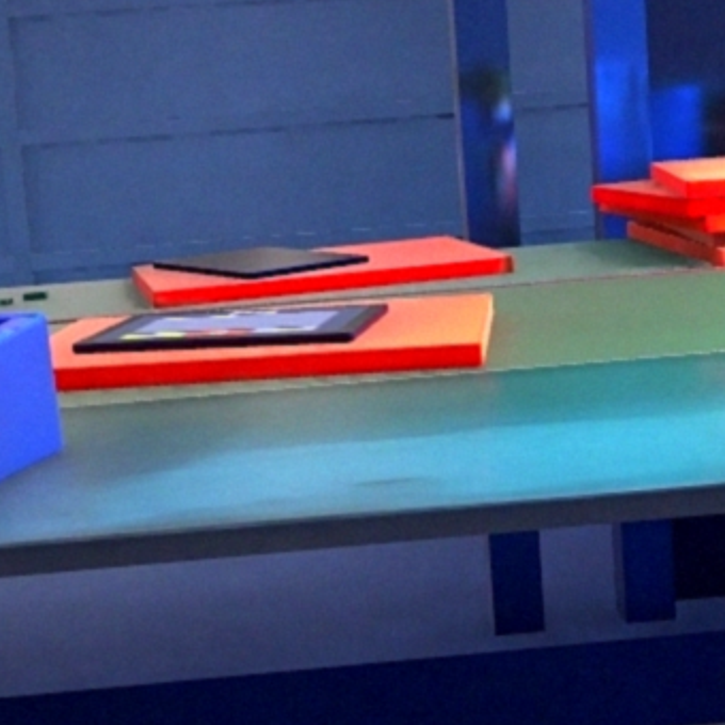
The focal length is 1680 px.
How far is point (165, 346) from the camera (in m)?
1.422
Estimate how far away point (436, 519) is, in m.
0.968
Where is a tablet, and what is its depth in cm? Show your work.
Location: (146, 340)
Edge pixels: (89, 335), (374, 322)
Size in pixels = √((374 − 89)² + (335 − 322)²) = 285 px
Real size ≈ 25.3 cm
Depth = focal length × real size / size in pixels = 1680 × 25.3 / 285 = 149.1 cm
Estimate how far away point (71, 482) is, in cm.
105.4
